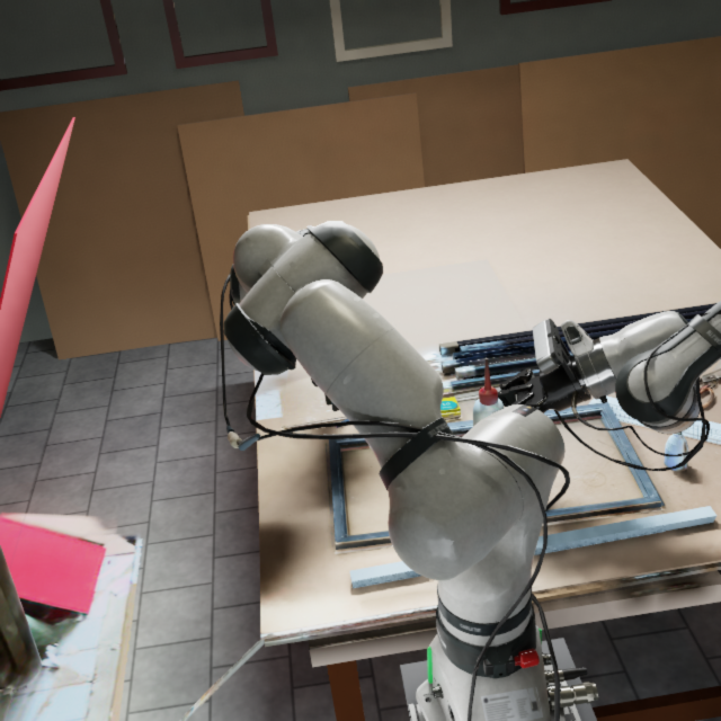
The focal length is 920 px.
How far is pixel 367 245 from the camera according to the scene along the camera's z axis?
1.12 meters

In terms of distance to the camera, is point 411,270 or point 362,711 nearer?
point 362,711

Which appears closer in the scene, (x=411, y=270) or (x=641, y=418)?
(x=641, y=418)

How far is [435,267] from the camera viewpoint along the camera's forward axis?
2.32 m

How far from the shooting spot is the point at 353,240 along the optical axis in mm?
1104

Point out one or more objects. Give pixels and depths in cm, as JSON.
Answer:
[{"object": "long dark bar", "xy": [444, 349], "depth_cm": 194.9}]

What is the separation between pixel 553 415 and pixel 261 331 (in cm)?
80.3

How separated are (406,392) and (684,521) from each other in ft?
2.25

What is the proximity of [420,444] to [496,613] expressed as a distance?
0.775ft

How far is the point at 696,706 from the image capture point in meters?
1.76

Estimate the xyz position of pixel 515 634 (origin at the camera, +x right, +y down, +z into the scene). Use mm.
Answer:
(182, 322, 1080)

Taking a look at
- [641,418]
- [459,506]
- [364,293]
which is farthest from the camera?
[641,418]

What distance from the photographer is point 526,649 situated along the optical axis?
108.8cm

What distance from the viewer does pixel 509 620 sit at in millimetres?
1059

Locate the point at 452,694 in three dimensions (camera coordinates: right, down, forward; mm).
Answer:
(110, 400, 1101)

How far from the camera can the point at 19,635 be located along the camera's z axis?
2.27 m

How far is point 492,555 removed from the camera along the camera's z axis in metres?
1.05

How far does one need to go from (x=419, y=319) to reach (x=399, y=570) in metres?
0.81
